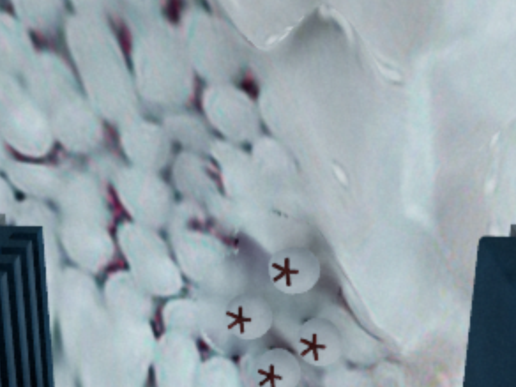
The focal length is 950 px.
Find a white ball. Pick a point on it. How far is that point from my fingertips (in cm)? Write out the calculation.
Where the fingertips would meet: at (256, 311), depth ~ 8.7 cm
White ball: at (315, 331), depth ~ 28.1 cm
Ahead = object depth - fingertip depth = 28.1 - 8.7 = 19.4 cm
Right of the fingertips ~ 1.5 cm
Down from the fingertips ~ 0.2 cm
Distance = sqrt(ahead**2 + right**2 + down**2) = sqrt(19.4**2 + 1.5**2 + 0.2**2) = 19.5 cm
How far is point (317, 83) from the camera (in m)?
0.242
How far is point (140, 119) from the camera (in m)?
0.274
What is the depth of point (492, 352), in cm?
7.8
